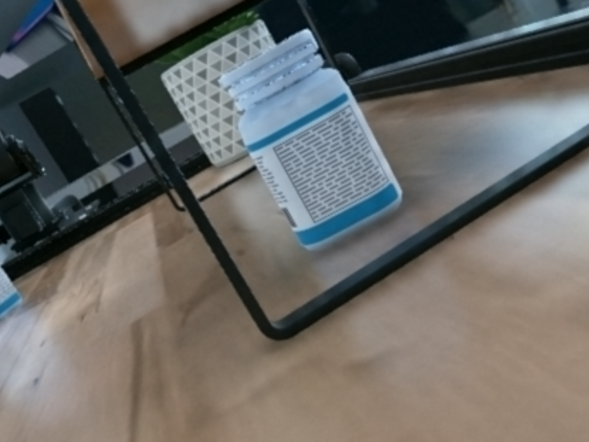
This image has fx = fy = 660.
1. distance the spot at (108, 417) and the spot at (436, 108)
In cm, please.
The actual distance between the spot at (108, 417) and the spot at (436, 108) is close to 29.2cm.
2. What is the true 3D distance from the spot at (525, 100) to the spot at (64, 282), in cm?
Measured in 3D, the distance from the spot at (525, 100) to the spot at (64, 282) is 42.1cm.
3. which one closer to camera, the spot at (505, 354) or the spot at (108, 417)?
In the depth comparison of the spot at (505, 354) and the spot at (108, 417), the closer one is the spot at (505, 354).
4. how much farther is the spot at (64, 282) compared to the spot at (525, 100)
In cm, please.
The spot at (64, 282) sits deeper in the scene than the spot at (525, 100), by 25.1cm.
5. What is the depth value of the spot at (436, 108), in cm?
The image puts the spot at (436, 108) at a depth of 43.2cm.
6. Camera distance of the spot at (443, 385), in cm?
Measured from the camera, the spot at (443, 385) is 14.3cm away.
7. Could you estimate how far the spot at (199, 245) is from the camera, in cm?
The spot at (199, 245) lies at roughly 42.4cm from the camera.
